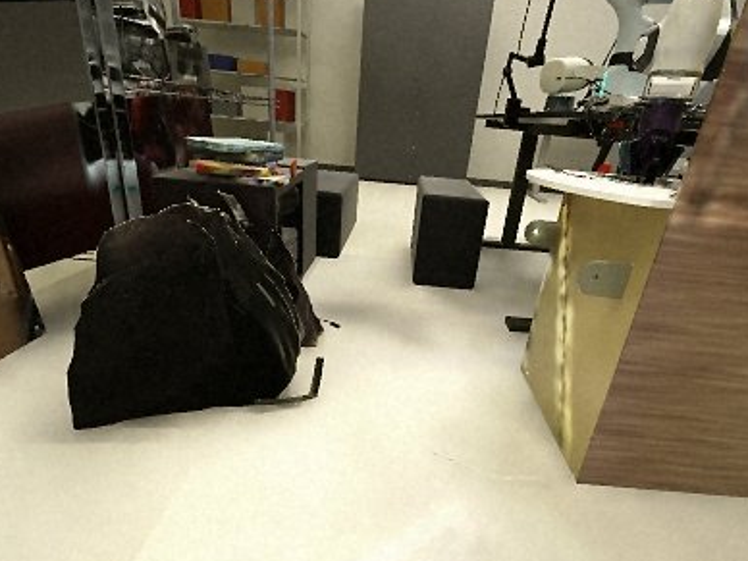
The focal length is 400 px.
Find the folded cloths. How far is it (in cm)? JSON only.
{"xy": [251, 155], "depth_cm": 106.2}
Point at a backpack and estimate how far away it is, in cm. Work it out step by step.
Position in the image: (164, 292)
Endpoints: (173, 204), (199, 410)
Span in pixels = sqrt((199 - 173)^2 + (410 - 204)^2) = 208 px
Physical span: about 45.6 cm
Depth = focal length * physical span / span in pixels = 400 * 45.6 / 208 = 87.7 cm
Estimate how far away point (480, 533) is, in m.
0.69
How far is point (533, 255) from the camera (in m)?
2.27
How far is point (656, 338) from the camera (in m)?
0.67
